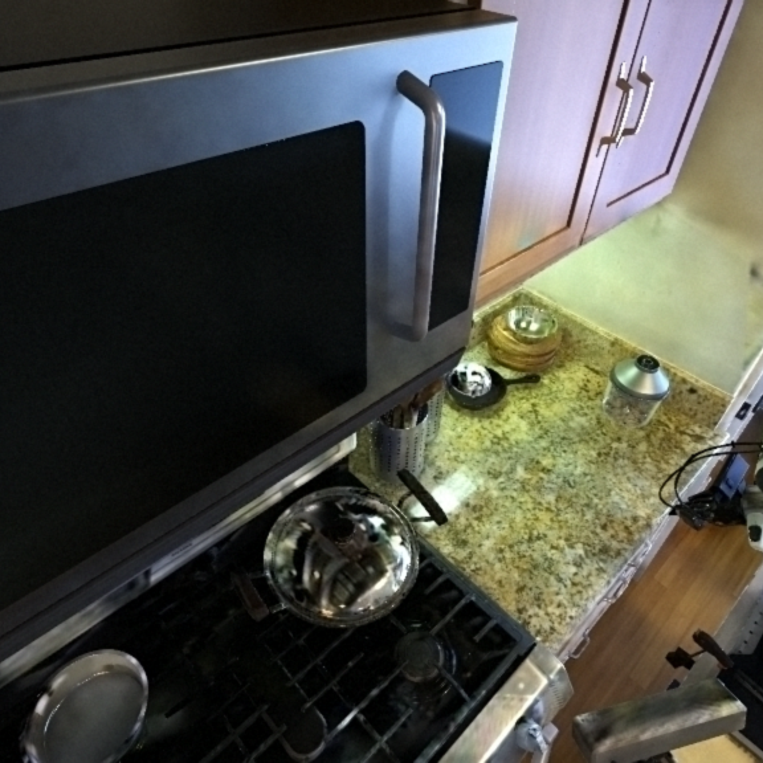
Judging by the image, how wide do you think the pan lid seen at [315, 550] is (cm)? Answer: 27.1
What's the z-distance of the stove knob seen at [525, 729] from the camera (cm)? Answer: 85.9
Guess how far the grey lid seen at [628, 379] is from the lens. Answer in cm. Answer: 129.6
